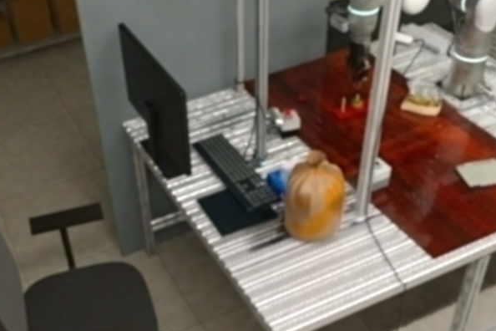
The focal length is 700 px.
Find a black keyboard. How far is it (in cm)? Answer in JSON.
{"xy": [218, 150], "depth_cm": 260.5}
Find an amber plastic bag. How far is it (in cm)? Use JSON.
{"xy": [311, 187], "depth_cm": 211.0}
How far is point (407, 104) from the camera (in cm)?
270.7
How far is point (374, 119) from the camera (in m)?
2.053
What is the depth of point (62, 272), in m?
2.592
